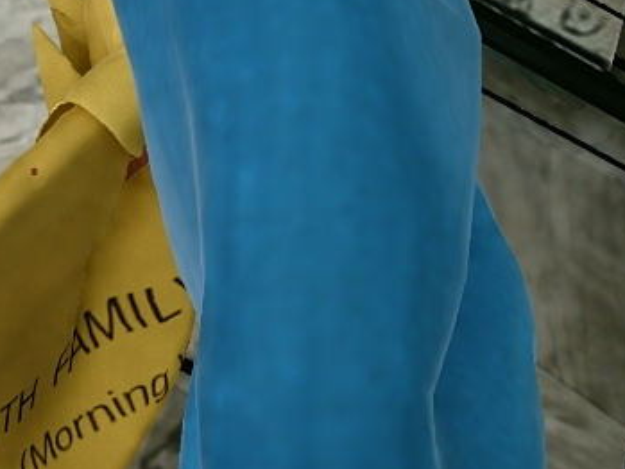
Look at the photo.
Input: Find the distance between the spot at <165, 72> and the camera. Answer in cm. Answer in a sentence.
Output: The range from the camera to the spot at <165, 72> is 12.3 centimeters.
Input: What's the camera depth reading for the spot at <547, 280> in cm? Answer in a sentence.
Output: The spot at <547, 280> lies at roughly 169.1 centimeters from the camera.
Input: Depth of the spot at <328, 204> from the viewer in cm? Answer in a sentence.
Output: The camera's distance to the spot at <328, 204> comes out to 9.8 centimeters.
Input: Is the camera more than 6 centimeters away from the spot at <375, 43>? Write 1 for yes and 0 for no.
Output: 1
